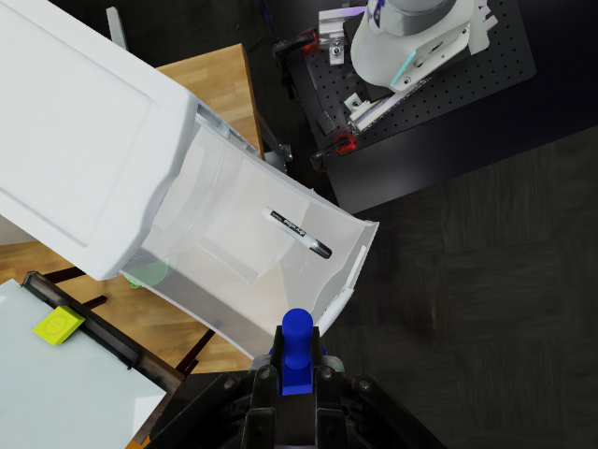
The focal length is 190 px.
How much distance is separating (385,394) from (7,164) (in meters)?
0.485

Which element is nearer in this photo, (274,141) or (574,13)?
(574,13)

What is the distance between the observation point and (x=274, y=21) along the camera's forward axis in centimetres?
47.4

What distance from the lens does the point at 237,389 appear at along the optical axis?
0.098 metres

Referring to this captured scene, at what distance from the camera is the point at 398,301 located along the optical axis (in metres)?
1.235

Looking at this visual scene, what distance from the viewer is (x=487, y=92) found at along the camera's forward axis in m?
0.436

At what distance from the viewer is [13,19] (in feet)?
0.754

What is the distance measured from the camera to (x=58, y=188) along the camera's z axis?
0.249 metres

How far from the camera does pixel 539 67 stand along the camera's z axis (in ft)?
1.408

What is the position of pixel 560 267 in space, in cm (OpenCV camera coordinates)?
(151.5, 24.7, 111.1)

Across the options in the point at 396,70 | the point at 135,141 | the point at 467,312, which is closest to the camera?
the point at 135,141

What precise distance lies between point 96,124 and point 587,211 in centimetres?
203.1

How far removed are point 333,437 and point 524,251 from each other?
1678 mm

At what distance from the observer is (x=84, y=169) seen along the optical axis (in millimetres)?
242

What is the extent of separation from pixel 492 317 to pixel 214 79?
1841mm

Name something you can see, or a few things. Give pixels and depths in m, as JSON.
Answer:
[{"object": "dark brown small stand", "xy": [160, 373], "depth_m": 0.392}, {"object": "yellow eraser", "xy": [53, 331], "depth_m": 0.360}]

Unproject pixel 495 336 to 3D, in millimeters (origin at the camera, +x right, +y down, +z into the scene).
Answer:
(1224, 695, 1192)
